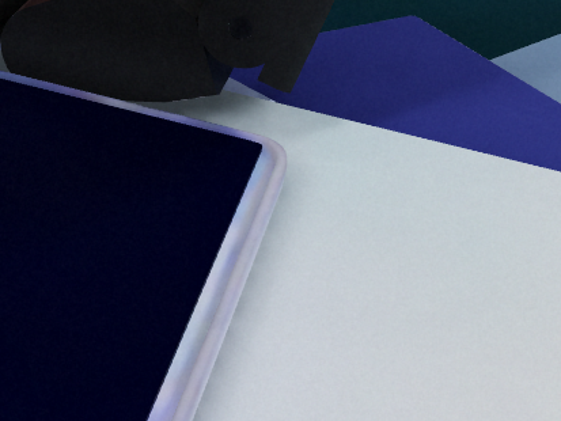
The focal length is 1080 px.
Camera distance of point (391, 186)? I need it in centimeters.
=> 26.9
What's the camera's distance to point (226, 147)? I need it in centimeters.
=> 26.0
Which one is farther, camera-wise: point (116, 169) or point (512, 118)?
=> point (512, 118)
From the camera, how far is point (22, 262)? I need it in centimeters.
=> 21.7
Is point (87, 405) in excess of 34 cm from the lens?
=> No.
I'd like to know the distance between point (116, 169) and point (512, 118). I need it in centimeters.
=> 12.2
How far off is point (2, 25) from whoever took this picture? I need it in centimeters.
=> 27.7
